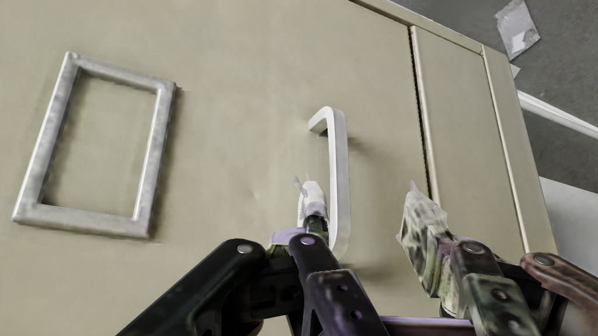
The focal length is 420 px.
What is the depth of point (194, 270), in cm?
10.6
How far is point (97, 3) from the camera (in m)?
0.232
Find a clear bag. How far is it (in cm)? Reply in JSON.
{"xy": [514, 23], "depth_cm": 156.0}
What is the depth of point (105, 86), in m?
0.215
